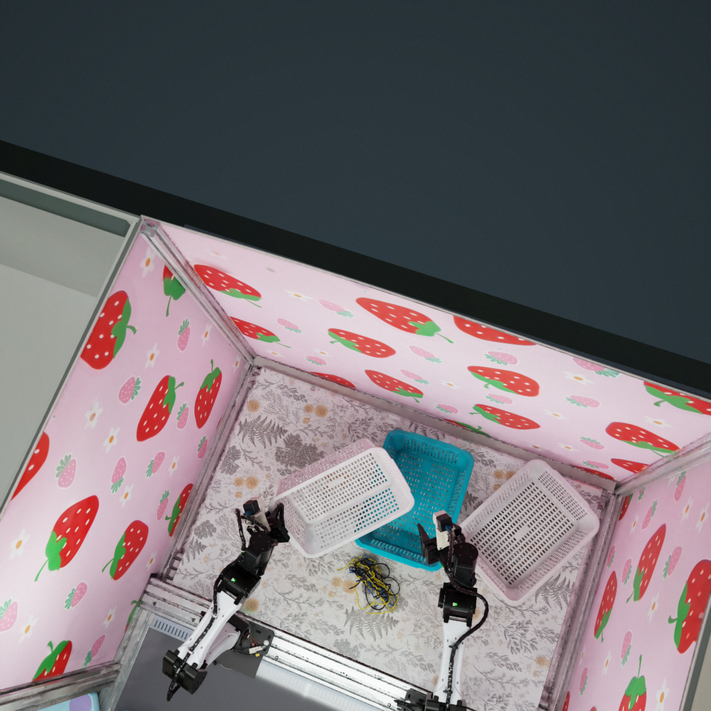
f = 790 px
Depth-wise, the teal plastic basket at (464, 461) exceeds the spot at pixel (315, 316) by 0.41 m.
Depth-wise, the white plastic basket at (311, 541) exceeds the spot at pixel (662, 440) by 0.47 m.
Depth-wise, the spot at pixel (424, 423) exceeds the spot at pixel (76, 587) by 0.53 m.
Depth-wise, the spot at pixel (298, 622) exceeds the spot at pixel (669, 386) by 0.86 m.
From the lens, the spot at pixel (310, 620) is about 2.29 m away.
Measured in 3D, the distance from the teal plastic basket at (464, 461) to the white plastic basket at (311, 541) is 0.50 m.
